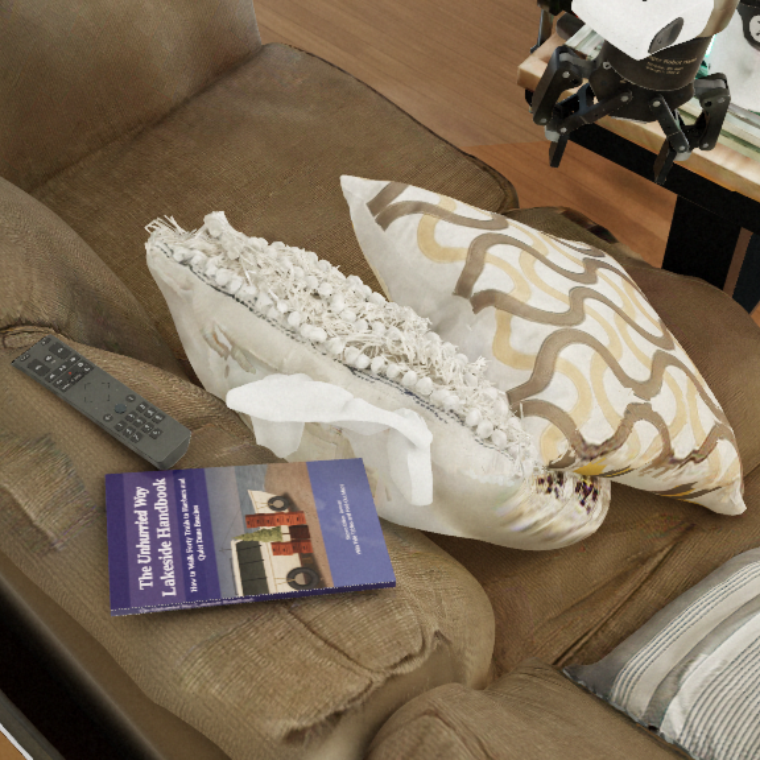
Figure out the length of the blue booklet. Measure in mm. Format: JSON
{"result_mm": 227}
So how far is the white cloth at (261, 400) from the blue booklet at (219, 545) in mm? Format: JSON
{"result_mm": 143}
